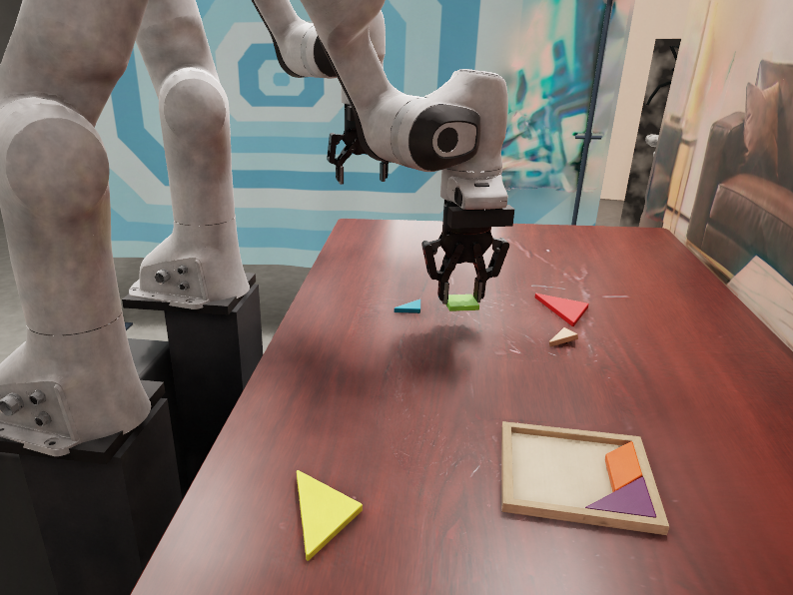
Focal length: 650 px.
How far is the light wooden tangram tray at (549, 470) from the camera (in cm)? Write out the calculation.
Actual size ≈ 16.1 cm
Edges: (501, 469), (656, 486)
Size in pixels = sqrt((656 - 501)^2 + (486 - 469)^2) = 156 px
Distance from the camera = focal length * actual size / size in pixels = 650 * 16.1 / 156 = 67.1 cm
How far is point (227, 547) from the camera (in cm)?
64.7
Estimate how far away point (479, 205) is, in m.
0.915
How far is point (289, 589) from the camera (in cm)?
59.7
